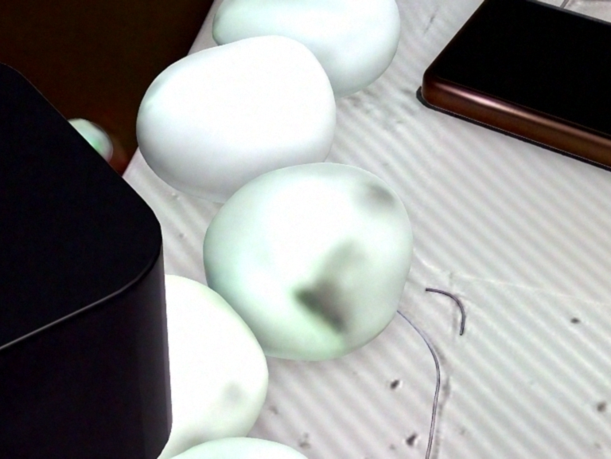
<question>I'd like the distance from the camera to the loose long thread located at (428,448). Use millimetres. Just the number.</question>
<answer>264</answer>
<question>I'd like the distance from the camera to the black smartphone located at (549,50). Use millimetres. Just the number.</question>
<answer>383</answer>
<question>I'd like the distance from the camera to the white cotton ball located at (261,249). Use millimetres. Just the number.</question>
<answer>264</answer>
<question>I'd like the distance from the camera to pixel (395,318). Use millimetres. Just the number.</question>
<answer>299</answer>
